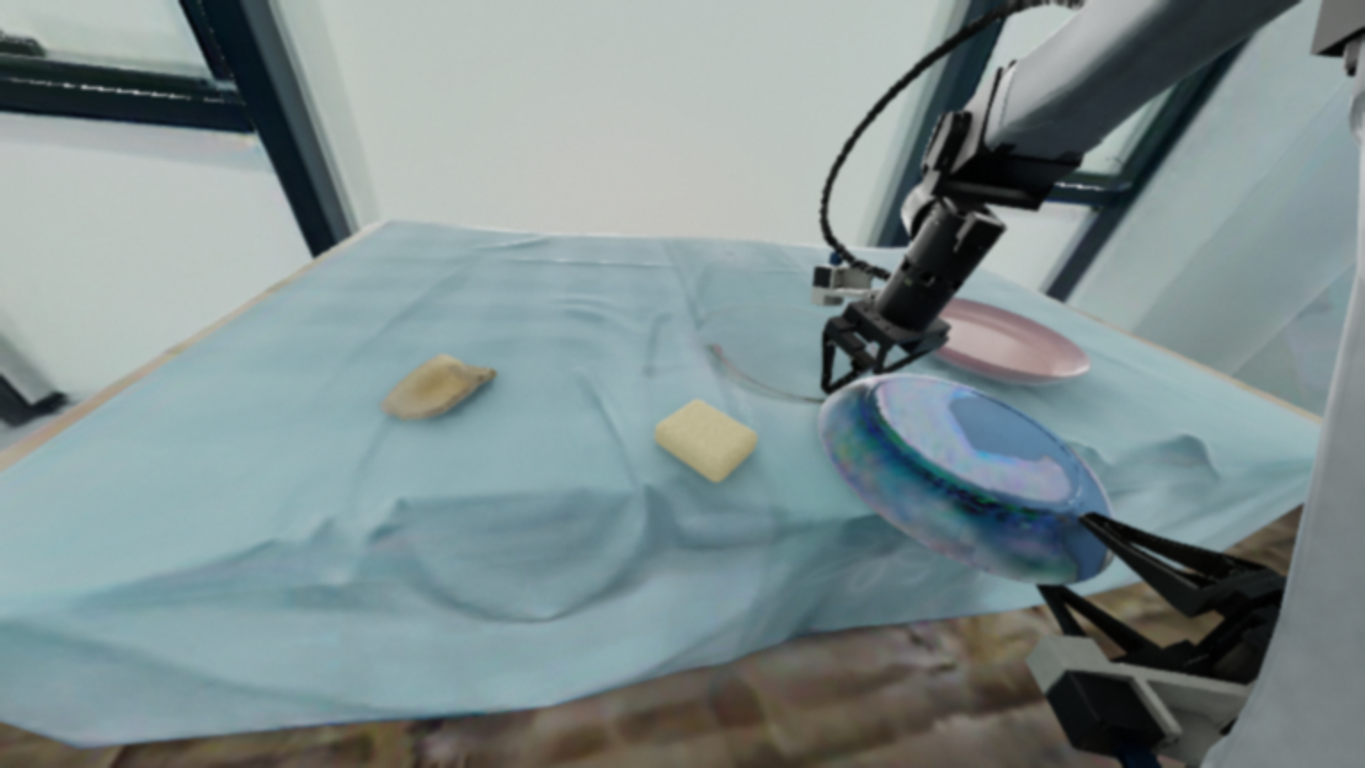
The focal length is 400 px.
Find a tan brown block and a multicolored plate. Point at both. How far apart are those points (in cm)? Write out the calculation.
Tan brown block: at (416, 402), depth ≈ 36.0 cm
Multicolored plate: at (980, 450), depth ≈ 35.2 cm
Offset across the image ≈ 50.8 cm
Depth offset = 36.0 - 35.2 = 0.8 cm
Total distance = √(offset across the image² + depth offset²) = √(50.8² + 0.8²) = 50.8 cm
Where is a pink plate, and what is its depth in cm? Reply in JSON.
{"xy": [983, 333], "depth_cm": 64.2}
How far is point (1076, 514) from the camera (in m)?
0.302
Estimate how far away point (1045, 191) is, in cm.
29.9
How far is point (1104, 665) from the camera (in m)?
0.216
